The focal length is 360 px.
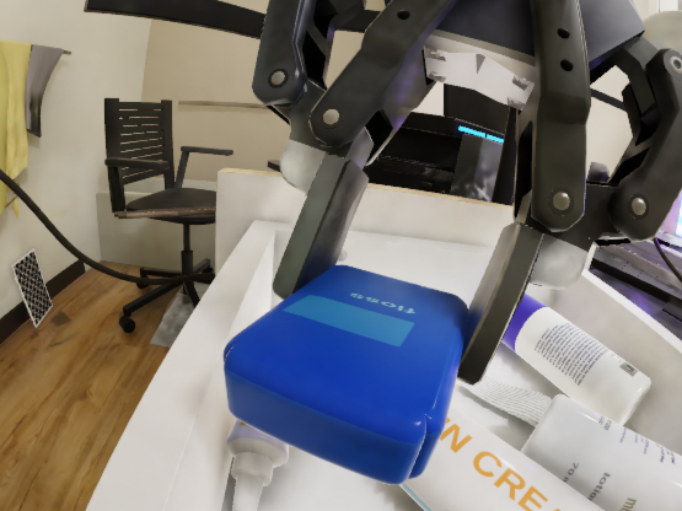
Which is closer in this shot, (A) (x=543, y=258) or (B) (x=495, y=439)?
(A) (x=543, y=258)

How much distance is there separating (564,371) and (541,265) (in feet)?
0.451

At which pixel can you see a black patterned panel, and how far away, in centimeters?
(23, 276), 105.9 centimeters

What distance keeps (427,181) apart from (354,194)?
21.40 inches

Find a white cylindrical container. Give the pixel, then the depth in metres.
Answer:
[579,359], 0.157 metres

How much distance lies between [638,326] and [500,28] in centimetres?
18.7

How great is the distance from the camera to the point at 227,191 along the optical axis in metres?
0.222

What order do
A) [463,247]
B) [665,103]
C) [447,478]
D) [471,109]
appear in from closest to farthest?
[665,103] < [447,478] < [463,247] < [471,109]

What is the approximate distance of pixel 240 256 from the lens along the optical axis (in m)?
0.171

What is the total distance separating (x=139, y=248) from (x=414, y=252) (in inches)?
74.02

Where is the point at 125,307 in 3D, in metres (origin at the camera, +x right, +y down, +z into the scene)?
(-0.829, 0.201, 1.193)

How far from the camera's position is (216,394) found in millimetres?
96

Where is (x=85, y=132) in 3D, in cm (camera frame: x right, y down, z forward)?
(-128.8, -61.3, 139.6)

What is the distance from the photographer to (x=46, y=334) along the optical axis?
1063 mm

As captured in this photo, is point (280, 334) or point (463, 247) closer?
point (280, 334)

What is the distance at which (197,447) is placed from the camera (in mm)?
75

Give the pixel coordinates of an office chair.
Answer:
[116,127]

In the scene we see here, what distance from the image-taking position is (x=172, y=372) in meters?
0.088

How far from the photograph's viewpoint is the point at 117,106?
1053 mm

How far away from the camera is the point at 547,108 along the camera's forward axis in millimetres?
62
